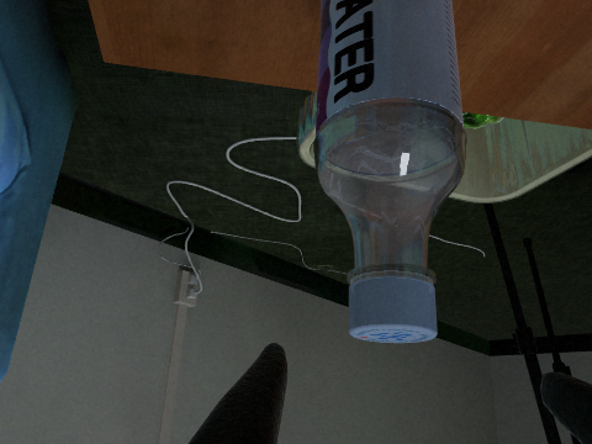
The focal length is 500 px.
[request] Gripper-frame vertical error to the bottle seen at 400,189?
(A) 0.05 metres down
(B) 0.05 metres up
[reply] B
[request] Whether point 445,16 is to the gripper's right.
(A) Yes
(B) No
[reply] A
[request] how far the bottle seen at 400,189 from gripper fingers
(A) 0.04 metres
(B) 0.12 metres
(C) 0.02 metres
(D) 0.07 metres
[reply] D
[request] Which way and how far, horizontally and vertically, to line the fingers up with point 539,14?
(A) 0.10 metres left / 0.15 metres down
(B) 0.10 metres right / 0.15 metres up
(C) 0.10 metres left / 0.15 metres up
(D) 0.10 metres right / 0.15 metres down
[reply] B
